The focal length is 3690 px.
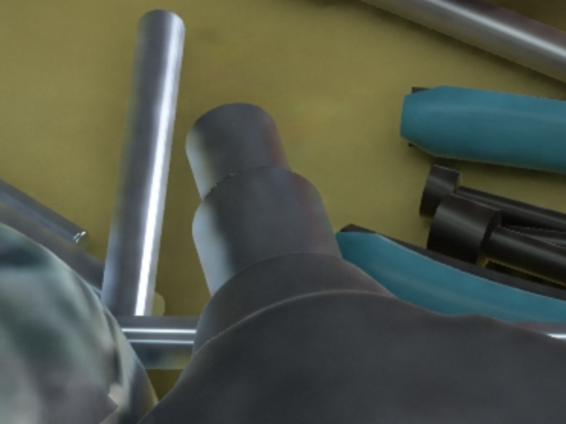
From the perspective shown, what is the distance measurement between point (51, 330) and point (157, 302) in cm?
4.4

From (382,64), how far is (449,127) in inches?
1.30

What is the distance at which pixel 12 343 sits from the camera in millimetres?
553

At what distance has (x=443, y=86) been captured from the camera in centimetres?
63.2

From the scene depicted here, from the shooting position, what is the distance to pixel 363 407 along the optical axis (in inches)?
19.93

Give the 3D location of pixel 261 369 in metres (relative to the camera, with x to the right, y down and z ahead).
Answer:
(-0.003, 0.022, 0.516)

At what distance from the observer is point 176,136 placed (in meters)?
0.642

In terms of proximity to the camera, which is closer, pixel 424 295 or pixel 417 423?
pixel 417 423

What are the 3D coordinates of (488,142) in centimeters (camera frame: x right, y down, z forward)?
(3.5, -1.2, 62.8)

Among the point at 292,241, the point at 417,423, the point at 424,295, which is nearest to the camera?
the point at 417,423

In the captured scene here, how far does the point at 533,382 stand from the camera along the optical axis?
1.691 ft

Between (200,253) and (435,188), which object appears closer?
(200,253)

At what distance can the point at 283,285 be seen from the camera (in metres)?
0.538

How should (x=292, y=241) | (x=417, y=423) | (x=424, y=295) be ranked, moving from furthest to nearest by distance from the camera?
(x=424, y=295) → (x=292, y=241) → (x=417, y=423)

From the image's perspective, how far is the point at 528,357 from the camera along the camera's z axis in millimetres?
519

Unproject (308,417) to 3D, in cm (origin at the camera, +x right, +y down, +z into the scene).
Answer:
(0.4, 2.8, 50.6)

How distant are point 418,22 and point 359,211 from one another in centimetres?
4.9

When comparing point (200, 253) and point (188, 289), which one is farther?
point (188, 289)

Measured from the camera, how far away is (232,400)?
512 mm

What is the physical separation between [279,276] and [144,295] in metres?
0.050

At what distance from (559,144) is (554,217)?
0.014m

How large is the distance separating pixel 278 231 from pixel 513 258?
0.065 metres

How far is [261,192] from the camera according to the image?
0.565 m
